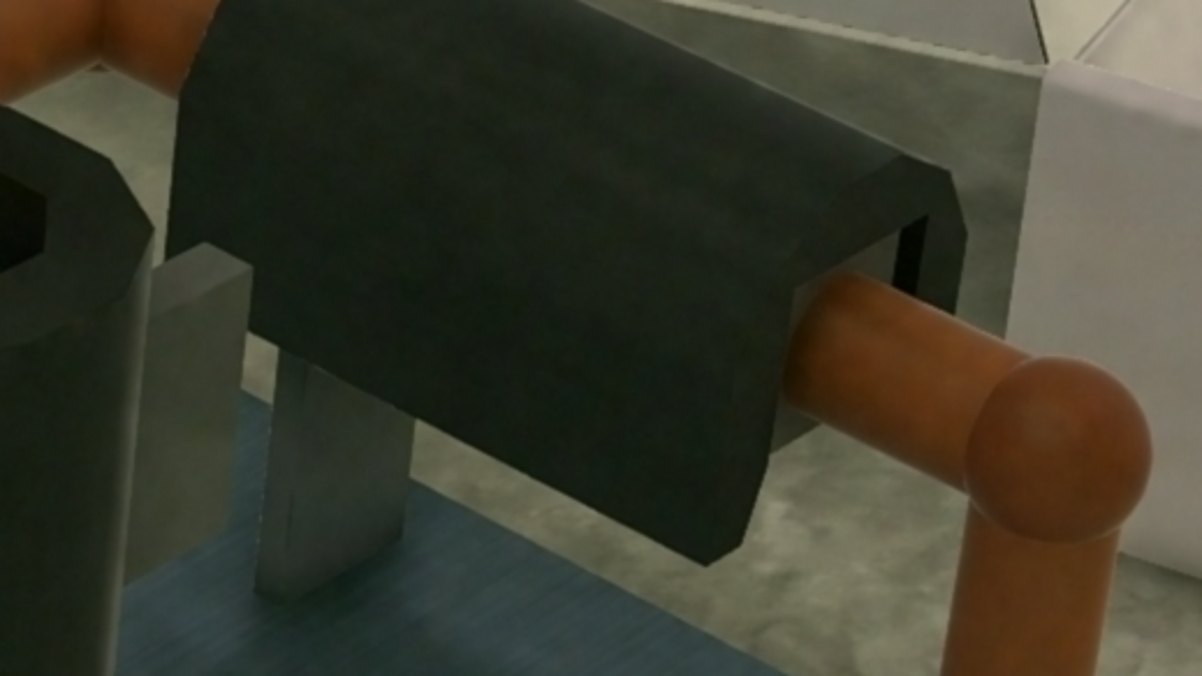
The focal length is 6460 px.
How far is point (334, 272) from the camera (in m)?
0.693
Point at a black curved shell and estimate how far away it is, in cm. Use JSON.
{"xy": [380, 130], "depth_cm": 68.6}
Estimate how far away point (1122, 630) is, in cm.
76.5
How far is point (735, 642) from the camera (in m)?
0.755
